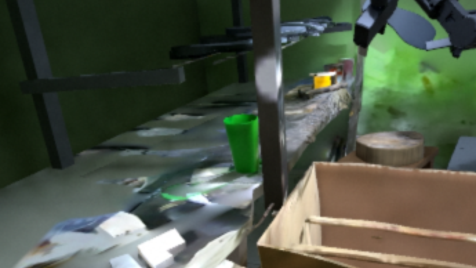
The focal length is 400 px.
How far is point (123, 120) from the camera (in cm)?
156.1
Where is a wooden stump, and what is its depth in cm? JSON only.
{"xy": [381, 144], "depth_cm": 119.2}
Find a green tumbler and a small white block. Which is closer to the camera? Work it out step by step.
Green tumbler: at (244, 136), depth ≈ 79.6 cm
Small white block: at (167, 242), depth ≈ 58.4 cm
Compare the depths: 58.4 < 79.6
Closer: small white block
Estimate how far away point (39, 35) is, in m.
0.944
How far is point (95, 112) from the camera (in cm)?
140.7
